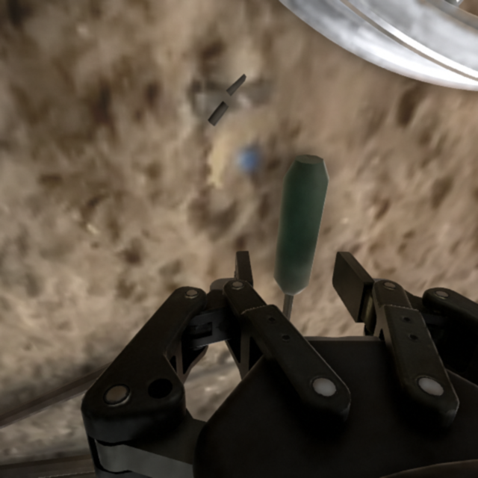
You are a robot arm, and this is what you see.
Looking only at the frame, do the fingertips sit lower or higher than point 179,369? higher
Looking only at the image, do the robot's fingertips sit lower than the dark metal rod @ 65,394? no
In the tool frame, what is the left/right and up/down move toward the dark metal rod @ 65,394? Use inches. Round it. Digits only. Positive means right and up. -7, -6
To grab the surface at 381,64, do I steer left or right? right
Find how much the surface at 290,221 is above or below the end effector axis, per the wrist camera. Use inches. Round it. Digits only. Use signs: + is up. 1
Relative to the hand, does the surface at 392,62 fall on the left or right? right
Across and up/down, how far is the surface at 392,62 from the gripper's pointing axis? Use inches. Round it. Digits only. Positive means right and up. 2, 4
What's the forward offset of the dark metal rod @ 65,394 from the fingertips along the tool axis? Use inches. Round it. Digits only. 2
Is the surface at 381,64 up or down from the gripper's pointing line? up
